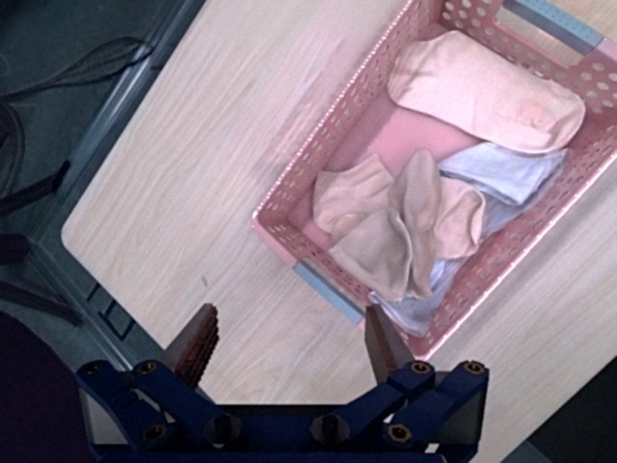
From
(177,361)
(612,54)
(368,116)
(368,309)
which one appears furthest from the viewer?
(368,116)

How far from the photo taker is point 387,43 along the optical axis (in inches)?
12.53

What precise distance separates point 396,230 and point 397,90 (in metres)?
0.158

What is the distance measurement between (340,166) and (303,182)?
50 millimetres

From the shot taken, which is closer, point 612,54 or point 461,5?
point 612,54

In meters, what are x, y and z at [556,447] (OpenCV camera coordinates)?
(0.398, 0.345, 0.569)

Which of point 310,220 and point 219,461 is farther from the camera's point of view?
point 310,220

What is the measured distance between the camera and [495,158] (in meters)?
0.353

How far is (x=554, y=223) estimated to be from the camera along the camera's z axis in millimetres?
281

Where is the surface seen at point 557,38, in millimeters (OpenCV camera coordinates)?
(201, -156, 287)

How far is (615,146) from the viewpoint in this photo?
274 mm

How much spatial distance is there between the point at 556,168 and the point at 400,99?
0.540 ft

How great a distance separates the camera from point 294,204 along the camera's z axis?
0.414 meters

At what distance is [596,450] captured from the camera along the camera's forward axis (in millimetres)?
555

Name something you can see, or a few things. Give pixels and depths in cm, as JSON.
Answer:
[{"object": "pink basket", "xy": [391, 126], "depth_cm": 38.8}, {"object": "pinkish-beige sock", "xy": [353, 235], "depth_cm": 34.4}, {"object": "pale blue sock", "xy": [489, 166], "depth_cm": 34.7}, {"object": "pale pink sock", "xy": [449, 91], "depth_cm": 36.7}]

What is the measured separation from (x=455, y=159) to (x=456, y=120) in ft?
0.143

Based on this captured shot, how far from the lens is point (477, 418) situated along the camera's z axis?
12.1 cm

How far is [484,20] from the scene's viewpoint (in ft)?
1.060
